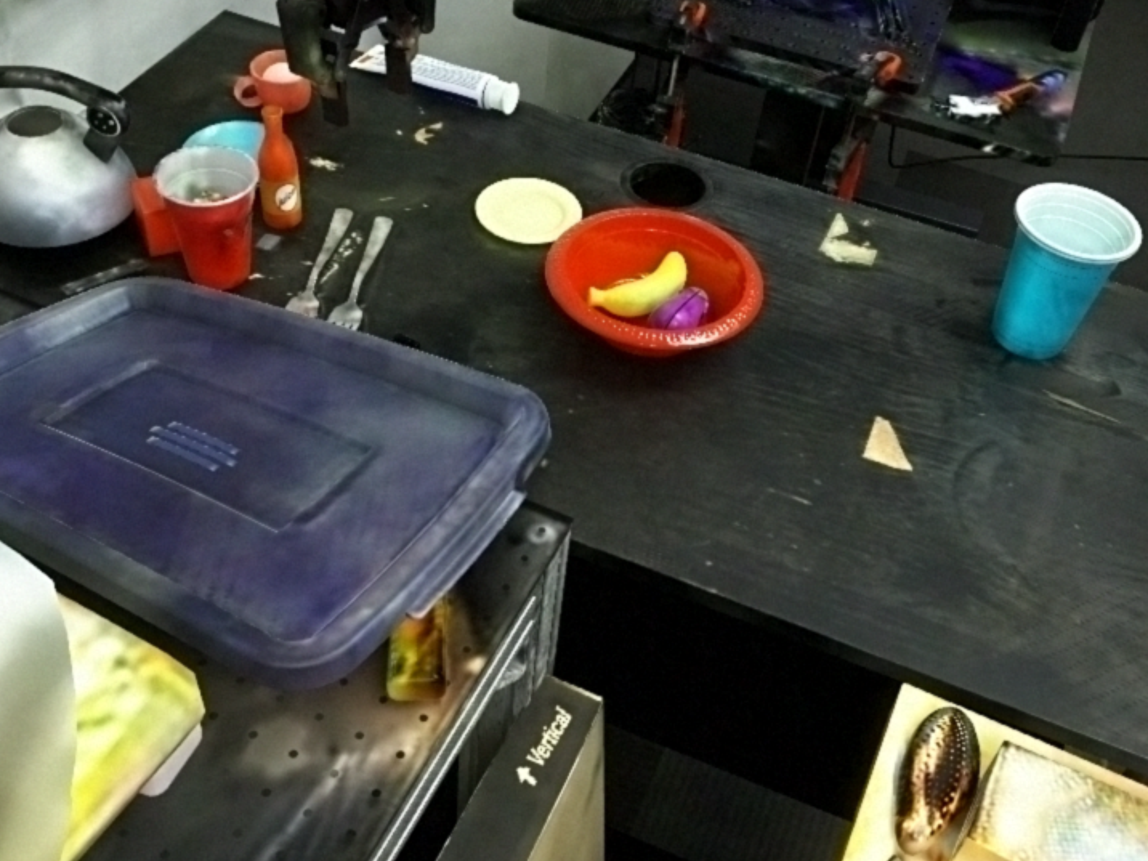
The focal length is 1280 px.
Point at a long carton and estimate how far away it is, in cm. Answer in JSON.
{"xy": [509, 816], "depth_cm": 83.1}
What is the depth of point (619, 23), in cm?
138.5
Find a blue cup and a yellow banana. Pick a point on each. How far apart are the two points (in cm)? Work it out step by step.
Blue cup: at (1075, 236), depth ≈ 106.4 cm
Yellow banana: at (622, 300), depth ≈ 104.4 cm
Gap in the image plane ≈ 38.1 cm
Depth gap = 106.4 - 104.4 = 2.0 cm
Total distance = √(gap in the image plane² + depth gap²) = √(38.1² + 2.0²) = 38.2 cm
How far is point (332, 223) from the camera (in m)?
1.120
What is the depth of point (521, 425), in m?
0.770
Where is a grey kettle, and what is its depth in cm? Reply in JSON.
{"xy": [63, 193], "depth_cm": 101.9}
